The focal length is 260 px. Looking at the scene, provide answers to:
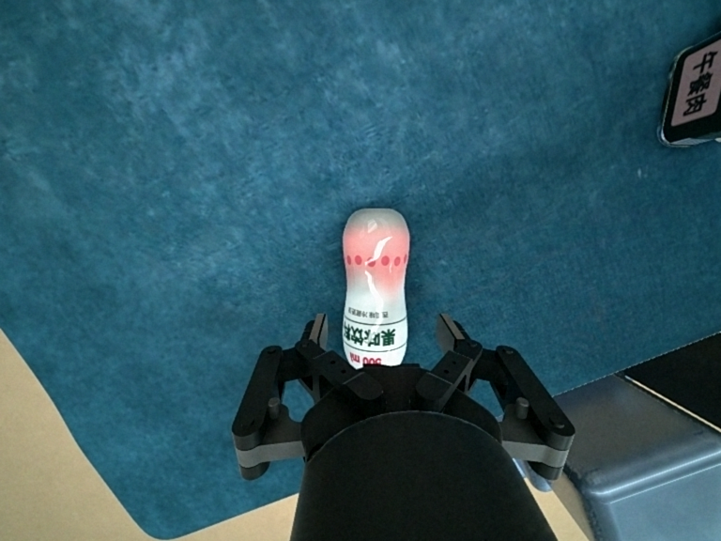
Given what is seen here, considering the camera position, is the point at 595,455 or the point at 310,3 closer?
the point at 310,3

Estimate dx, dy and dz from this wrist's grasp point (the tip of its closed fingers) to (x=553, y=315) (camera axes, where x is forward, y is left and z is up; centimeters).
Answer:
(10.9, -22.1, -1.4)

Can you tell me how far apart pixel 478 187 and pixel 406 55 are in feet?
0.515

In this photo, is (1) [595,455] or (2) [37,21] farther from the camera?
(1) [595,455]

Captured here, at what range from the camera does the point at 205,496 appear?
361 millimetres

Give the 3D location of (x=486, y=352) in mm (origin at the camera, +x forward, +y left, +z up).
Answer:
(155, -76, -50)

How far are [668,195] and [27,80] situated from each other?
2.337 ft

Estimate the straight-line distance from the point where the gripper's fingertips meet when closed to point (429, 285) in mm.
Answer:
124

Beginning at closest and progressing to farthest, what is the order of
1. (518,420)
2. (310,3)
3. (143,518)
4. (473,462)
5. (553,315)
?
(473,462), (518,420), (310,3), (553,315), (143,518)

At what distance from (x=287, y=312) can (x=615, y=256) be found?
1.302 ft

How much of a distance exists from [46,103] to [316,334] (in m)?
0.395

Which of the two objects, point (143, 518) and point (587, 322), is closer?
point (587, 322)

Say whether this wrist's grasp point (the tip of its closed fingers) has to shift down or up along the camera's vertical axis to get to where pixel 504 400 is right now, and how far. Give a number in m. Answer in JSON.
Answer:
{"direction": "down", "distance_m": 0.029}

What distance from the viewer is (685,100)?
0.254m

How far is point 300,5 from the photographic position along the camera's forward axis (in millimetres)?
258

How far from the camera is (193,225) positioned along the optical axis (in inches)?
11.67

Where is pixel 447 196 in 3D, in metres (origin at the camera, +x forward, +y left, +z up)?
(0.290, -0.099, 0.084)

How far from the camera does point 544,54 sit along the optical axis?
266mm

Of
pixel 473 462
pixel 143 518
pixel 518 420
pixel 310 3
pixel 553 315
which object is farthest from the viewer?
pixel 143 518

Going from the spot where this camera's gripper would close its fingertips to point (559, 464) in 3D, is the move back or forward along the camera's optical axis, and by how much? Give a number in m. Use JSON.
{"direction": "back", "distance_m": 0.104}

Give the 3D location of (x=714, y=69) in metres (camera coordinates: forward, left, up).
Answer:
(0.233, -0.324, 0.184)

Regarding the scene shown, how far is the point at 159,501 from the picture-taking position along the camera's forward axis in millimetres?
362

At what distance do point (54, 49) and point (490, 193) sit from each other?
487 millimetres

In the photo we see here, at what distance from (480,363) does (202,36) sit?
1.292ft

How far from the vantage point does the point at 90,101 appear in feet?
0.899

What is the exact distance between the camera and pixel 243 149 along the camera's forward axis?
282mm

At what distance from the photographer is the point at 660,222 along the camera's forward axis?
0.295 m
